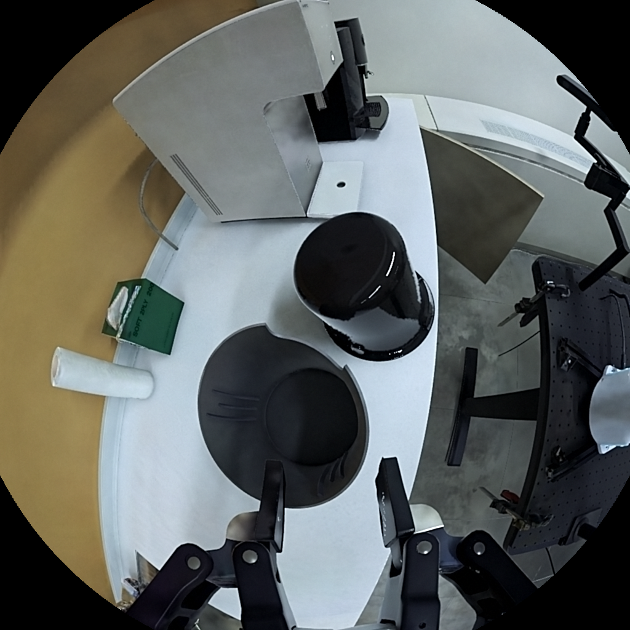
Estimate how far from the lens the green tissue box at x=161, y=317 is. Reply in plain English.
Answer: Around 40.1cm.
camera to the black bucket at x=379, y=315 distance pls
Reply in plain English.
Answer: 23.8cm from the camera.
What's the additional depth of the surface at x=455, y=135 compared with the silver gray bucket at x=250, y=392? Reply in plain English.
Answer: Roughly 37.3cm farther from the camera.
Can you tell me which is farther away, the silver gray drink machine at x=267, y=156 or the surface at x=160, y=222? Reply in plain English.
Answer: That would be the surface at x=160, y=222.
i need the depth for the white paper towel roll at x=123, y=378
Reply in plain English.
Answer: Somewhere near 33.6cm.
